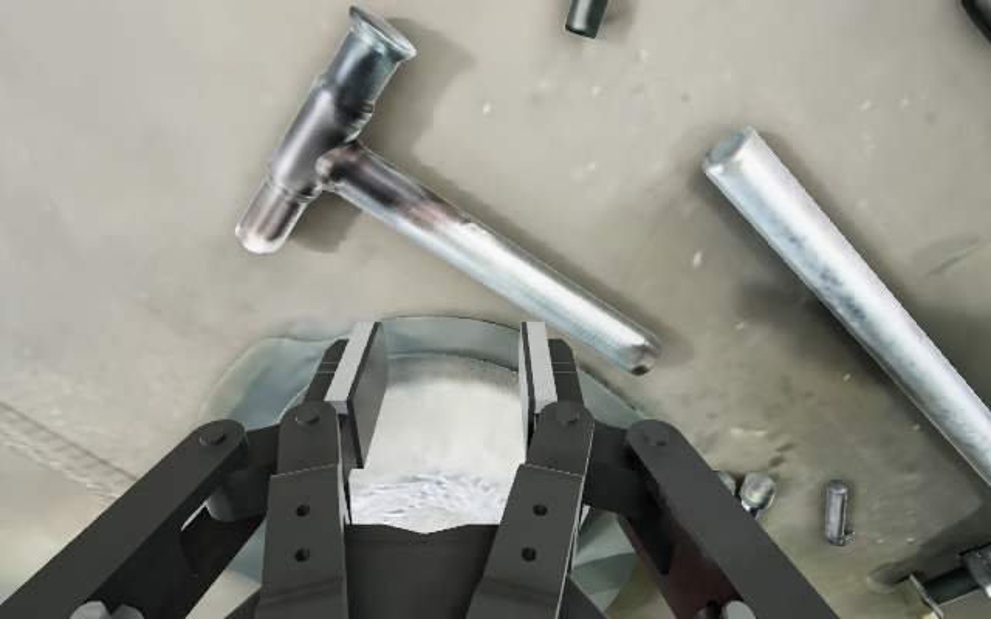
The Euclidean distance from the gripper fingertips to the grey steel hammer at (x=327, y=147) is 136 mm.
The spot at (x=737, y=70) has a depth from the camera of 261 mm.
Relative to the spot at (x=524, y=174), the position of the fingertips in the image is lower.
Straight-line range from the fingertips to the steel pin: 343 mm.
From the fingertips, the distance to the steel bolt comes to 288 mm.
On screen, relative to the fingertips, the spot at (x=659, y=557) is lower.
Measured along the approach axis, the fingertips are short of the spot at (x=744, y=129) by 131 mm.
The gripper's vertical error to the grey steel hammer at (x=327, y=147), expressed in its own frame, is 28 mm up.
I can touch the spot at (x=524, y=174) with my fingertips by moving 27 mm right, 8 mm up and 144 mm forward.
